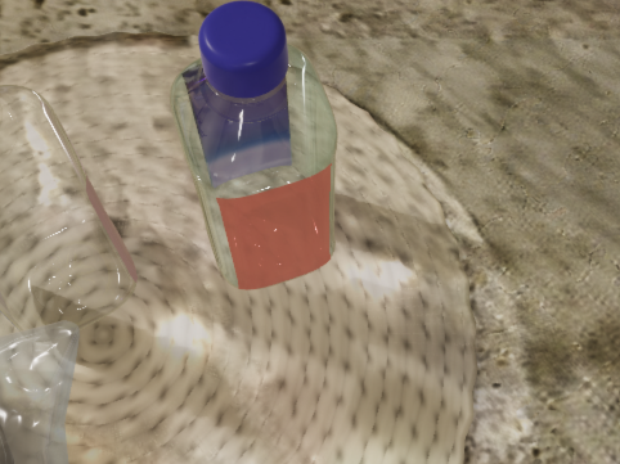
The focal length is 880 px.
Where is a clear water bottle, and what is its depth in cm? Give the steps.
Location: (273, 178)
Edge pixels: (194, 184), (336, 141)
Size in the image = sqrt((336 - 194)**2 + (184 - 141)**2) = 148 px
Physical size ~ 5.8 cm
Distance = focal length * physical size / size in the image = 880 * 5.8 / 148 = 34.5 cm
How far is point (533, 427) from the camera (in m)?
0.430
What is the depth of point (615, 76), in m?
0.533
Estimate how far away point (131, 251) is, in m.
0.455
